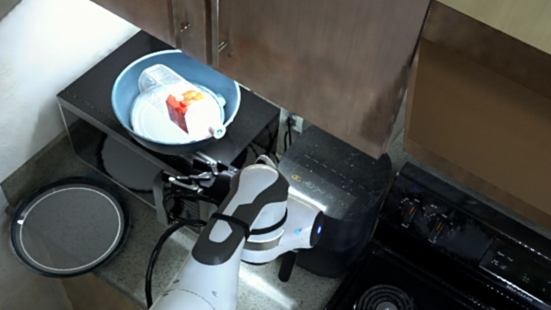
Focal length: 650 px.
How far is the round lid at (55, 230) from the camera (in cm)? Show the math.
True size ≈ 31.0 cm
Opposite edges: (10, 246), (127, 207)
Size in the image = √((127 − 10)² + (246 − 207)²) = 123 px
Depth = focal length × true size / size in the image = 650 × 31.0 / 123 = 163.8 cm
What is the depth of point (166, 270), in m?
1.69
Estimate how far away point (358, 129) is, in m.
1.20
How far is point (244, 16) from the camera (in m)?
1.16
